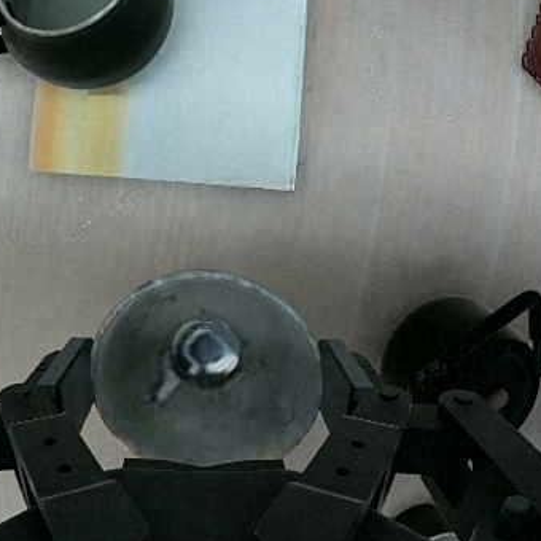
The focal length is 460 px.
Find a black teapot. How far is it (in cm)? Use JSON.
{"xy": [455, 326], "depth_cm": 22.3}
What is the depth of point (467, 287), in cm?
26.7
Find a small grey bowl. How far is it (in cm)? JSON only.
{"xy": [209, 401], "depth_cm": 15.8}
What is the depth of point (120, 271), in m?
0.259
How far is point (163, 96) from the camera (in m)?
0.240
